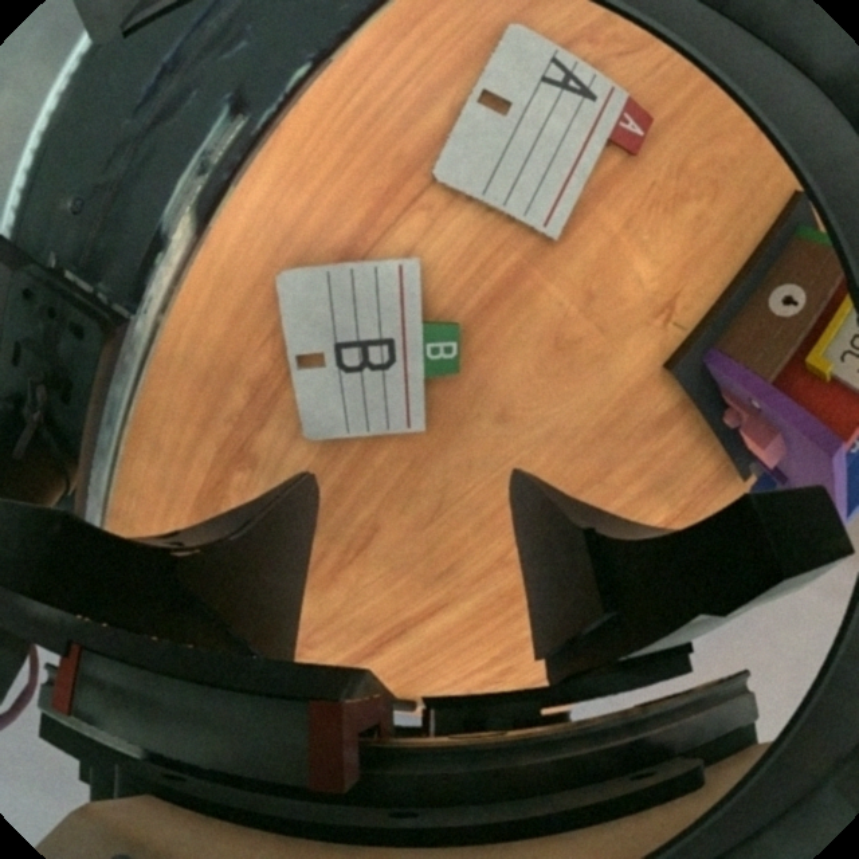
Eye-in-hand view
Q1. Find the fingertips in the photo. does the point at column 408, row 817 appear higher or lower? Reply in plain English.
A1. The point at column 408, row 817 is lower in the photo.

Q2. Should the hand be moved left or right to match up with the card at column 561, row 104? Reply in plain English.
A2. Horizontally, the card at column 561, row 104 is offset from the gripper to the right.

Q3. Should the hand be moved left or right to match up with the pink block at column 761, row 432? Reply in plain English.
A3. Horizontally, the pink block at column 761, row 432 is offset from the gripper to the right.

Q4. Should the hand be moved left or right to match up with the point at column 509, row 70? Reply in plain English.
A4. Horizontally, the point at column 509, row 70 is offset from the gripper to the right.

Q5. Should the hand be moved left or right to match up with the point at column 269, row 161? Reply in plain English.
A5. Horizontally, the point at column 269, row 161 is offset from the gripper to the left.

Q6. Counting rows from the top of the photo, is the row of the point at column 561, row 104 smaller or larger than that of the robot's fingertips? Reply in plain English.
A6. The row number is smaller for the point at column 561, row 104.

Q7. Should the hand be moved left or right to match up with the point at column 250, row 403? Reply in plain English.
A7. Horizontally, the point at column 250, row 403 is offset from the gripper to the left.

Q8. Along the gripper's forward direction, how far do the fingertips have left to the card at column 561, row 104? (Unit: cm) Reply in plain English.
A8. The approach-axis offset between the TCP and the card at column 561, row 104 is 9.6 centimeters.

